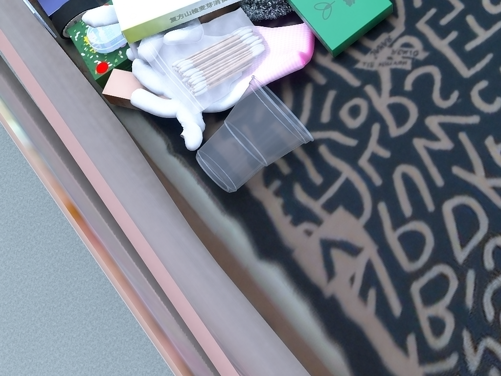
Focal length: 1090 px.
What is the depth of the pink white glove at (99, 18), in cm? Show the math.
Actual size ≈ 1.6 cm
Endpoints: (97, 7), (101, 26)
Size in the image = √((101 − 97)² + (26 − 7)²) = 19 px
Depth = focal length × actual size ÷ size in the image = 1090 × 1.6 ÷ 19 = 91.8 cm
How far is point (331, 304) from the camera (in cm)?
76.2
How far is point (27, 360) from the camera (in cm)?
168.9
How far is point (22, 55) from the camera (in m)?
0.377
